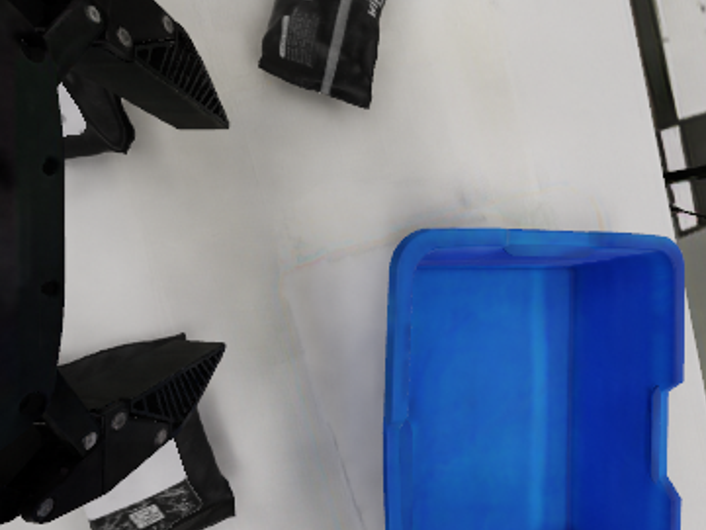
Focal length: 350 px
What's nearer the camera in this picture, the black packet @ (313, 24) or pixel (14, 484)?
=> pixel (14, 484)
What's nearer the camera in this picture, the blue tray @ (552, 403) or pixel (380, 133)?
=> pixel (380, 133)
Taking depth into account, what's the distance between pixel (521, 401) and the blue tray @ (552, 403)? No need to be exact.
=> ~4 cm
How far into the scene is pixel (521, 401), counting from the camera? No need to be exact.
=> ~33 cm
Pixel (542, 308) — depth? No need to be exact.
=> ~33 cm
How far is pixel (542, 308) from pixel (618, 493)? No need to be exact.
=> ~17 cm
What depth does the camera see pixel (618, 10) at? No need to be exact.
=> ~33 cm
